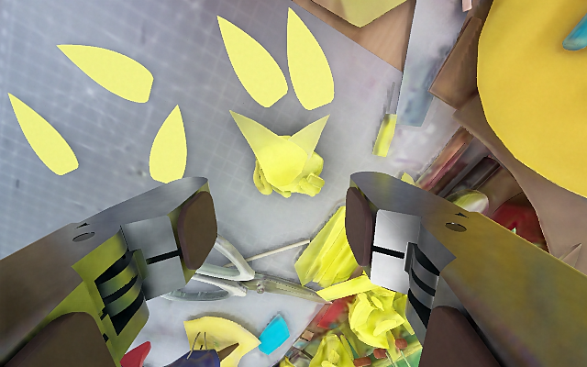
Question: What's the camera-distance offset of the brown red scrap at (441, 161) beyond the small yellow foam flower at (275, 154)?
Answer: 1.1 inches

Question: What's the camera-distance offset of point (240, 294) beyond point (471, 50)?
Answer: 2.4 inches

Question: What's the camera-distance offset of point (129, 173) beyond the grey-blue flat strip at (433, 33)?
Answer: 1.4 inches

